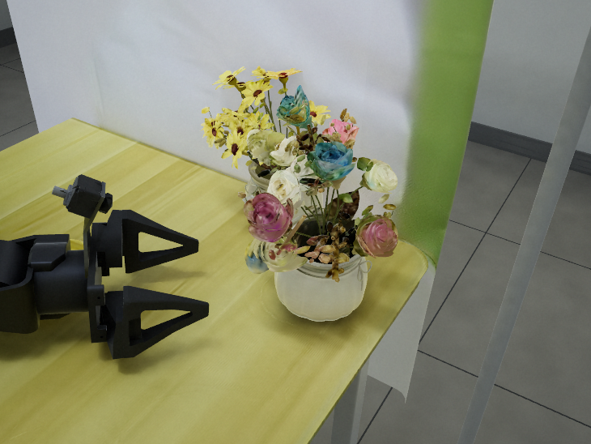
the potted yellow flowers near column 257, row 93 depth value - 66.6 cm
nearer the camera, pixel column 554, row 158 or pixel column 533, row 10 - Pixel column 554, row 158
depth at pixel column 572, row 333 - 163.2 cm
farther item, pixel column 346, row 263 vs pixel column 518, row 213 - Pixel column 518, row 213
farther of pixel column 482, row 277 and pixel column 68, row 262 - Pixel column 482, row 277
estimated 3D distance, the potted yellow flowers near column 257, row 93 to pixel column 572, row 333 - 132.0 cm
